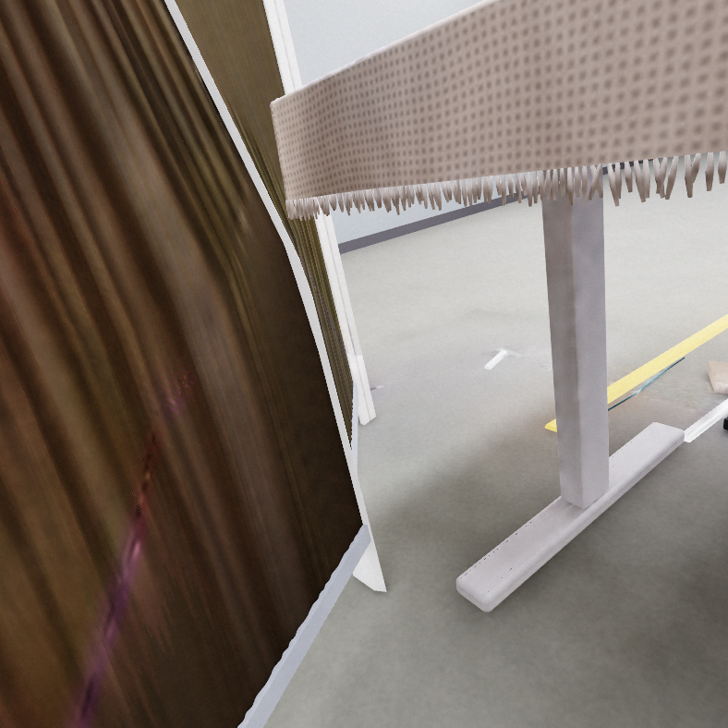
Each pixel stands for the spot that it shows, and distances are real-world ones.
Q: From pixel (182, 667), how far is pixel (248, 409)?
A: Best guess: 251mm.
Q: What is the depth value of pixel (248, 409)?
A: 574mm from the camera.
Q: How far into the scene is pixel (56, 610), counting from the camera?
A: It's about 385mm away.
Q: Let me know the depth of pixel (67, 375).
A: Roughly 392mm from the viewpoint.
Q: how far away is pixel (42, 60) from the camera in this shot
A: Maybe 402mm.
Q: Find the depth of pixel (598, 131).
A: Close to 311mm.
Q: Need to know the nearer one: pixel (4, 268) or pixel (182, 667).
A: Pixel (4, 268) is nearer.
